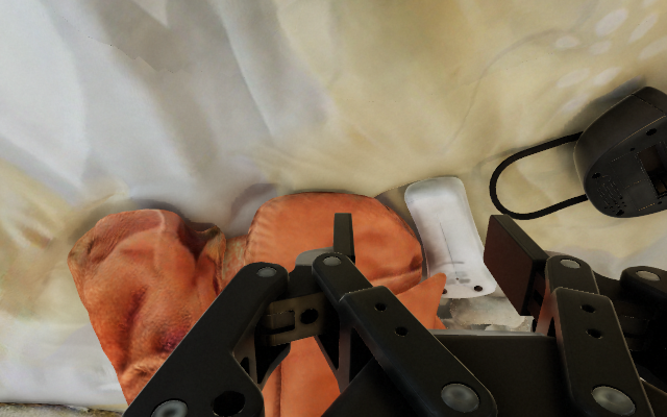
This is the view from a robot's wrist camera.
camera to pixel (167,284) distance pls
Tell me briefly. Answer: Close to 30 centimeters.
Which is nearer in depth, the black cable at (528,151) or pixel (633,117)? Answer in a sentence. Answer: The nearer one is pixel (633,117).
Estimate how far from the lens pixel (623,103) is. Tell me briefly. Answer: Estimated at 27 centimeters.
How much distance separates the camera from pixel (306,143)? Tell me briefly. Answer: Roughly 27 centimeters from the viewpoint.
Relative to the camera, is pixel (202,196) farther off than pixel (177,88)? Answer: Yep
Could you estimate how far pixel (322,370) is from the camera? Tell me briefly. Answer: Estimated at 30 centimeters.
how far is it pixel (322,370) to the black cable at (528,151)
Tell me briefly. Answer: Best guess: 22 centimeters.
